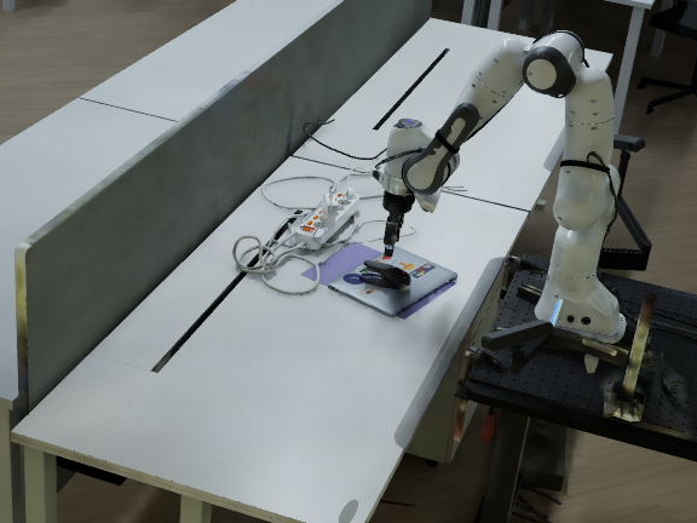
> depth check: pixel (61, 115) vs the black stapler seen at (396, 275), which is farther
That would be pixel (61, 115).
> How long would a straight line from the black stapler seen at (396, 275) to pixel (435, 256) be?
~0.9 ft
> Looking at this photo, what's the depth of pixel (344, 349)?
Roughly 10.2 ft from the viewpoint.
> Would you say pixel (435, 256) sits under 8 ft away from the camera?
no
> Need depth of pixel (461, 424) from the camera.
I'd say 10.3 ft.
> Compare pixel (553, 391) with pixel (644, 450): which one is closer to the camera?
Pixel (553, 391).
